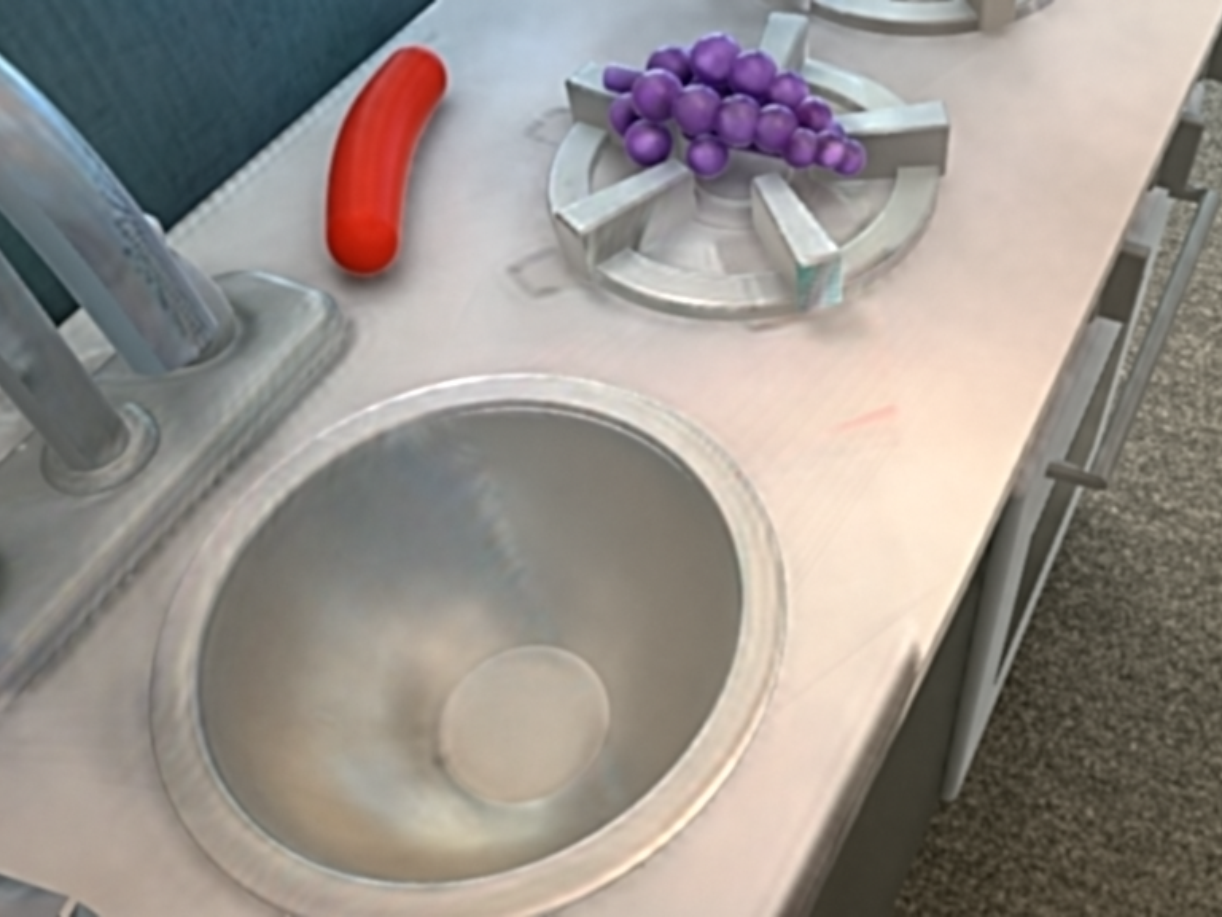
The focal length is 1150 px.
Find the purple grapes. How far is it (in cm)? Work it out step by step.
Position in the image: (729, 83)
Endpoints: (611, 106), (827, 104)
Size in the image = sqrt((827 - 611)^2 + (106 - 104)^2) = 216 px
Actual size ≈ 7.2 cm
Depth = focal length * actual size / size in the image = 1150 * 7.2 / 216 = 38.3 cm
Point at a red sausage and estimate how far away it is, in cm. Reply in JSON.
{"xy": [355, 222], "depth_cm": 35.7}
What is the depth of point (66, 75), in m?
0.377
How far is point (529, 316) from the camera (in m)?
0.361
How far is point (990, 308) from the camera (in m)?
0.352
